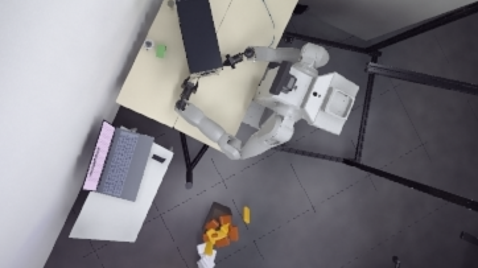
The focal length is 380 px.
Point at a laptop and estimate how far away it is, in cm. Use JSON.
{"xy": [112, 145], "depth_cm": 256.0}
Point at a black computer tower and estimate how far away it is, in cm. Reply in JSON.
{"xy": [205, 45], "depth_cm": 208.3}
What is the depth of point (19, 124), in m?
1.377
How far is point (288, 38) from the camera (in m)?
3.320
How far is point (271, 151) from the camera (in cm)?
333.5
